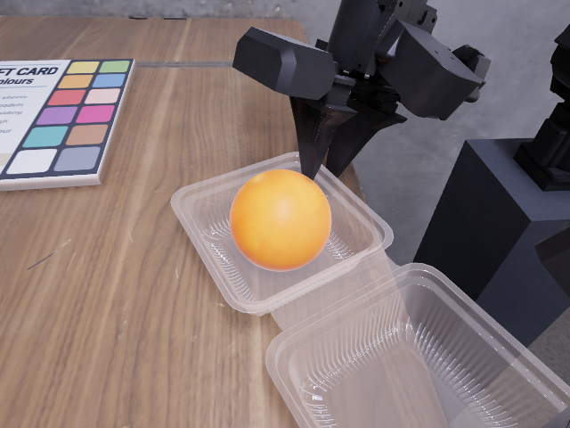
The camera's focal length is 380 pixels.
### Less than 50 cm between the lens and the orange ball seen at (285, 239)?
Yes.

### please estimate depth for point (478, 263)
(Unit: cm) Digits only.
44.0

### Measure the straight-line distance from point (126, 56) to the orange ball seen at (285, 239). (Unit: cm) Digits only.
49.8

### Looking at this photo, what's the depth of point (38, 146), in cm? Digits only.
38.4

